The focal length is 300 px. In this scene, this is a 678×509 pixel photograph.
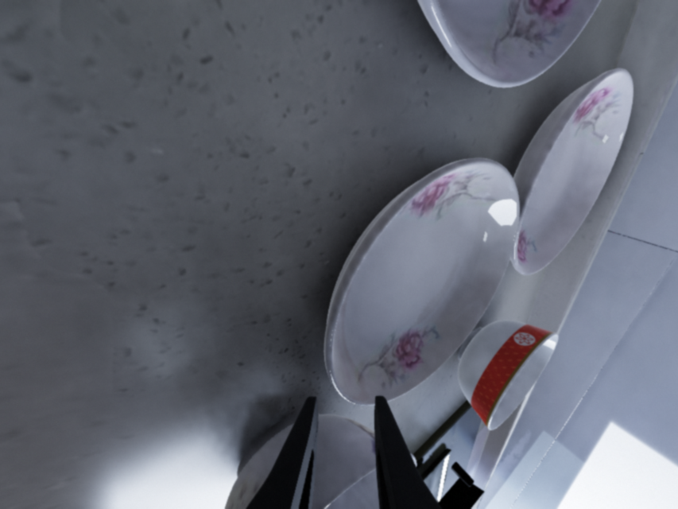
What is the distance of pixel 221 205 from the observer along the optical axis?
0.104 meters

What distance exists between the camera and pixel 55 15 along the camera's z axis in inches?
2.64

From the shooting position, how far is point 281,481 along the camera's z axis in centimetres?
7.3

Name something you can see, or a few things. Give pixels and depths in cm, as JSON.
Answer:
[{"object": "white flower plate", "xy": [370, 336], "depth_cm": 18.0}, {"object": "black kitchen equipment", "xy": [468, 495], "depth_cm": 36.6}]

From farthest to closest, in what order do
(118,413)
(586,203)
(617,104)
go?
(586,203) → (617,104) → (118,413)

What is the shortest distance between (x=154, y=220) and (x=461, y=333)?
0.677 ft

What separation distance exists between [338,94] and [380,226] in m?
0.051

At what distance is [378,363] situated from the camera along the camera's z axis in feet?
0.628

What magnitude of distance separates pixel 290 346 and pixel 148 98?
11.7 centimetres

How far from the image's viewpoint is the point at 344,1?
98 mm

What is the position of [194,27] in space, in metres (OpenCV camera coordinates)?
(-0.038, -0.060, 0.080)

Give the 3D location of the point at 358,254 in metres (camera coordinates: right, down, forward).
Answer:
(0.008, 0.000, 0.115)

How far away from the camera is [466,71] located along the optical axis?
4.21 inches

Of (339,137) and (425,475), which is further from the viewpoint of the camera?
(425,475)

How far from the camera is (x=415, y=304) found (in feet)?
0.641

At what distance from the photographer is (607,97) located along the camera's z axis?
21.1 cm

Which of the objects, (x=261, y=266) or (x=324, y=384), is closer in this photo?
(x=261, y=266)
